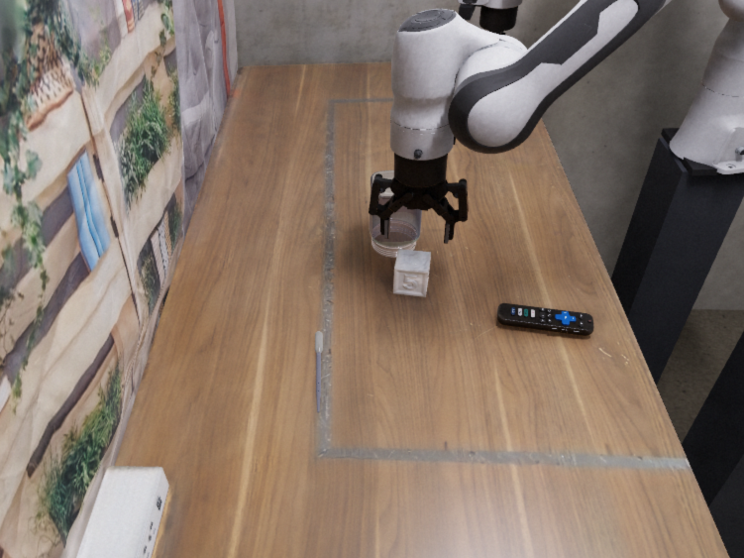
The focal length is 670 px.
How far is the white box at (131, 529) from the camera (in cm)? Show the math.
Real size ≈ 8.0 cm
Edge pixels: (89, 519), (156, 536)
Apparent size = √((156 - 89)² + (536 - 519)²) = 69 px
Depth = focal length · real size / apparent size = 670 · 8.0 / 69 = 77.7 cm
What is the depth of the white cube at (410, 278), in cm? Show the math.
Real size ≈ 7.4 cm
Edge pixels: (409, 295), (413, 250)
Apparent size = √((413 - 409)² + (295 - 250)²) = 45 px
Depth = focal length · real size / apparent size = 670 · 7.4 / 45 = 110.2 cm
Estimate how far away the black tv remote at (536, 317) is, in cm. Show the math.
Real size ≈ 14.0 cm
Edge pixels: (497, 313), (593, 325)
Apparent size = √((593 - 497)² + (325 - 313)²) = 97 px
Depth = focal length · real size / apparent size = 670 · 14.0 / 97 = 96.7 cm
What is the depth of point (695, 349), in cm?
213.7
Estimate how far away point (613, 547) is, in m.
0.763
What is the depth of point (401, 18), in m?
1.723
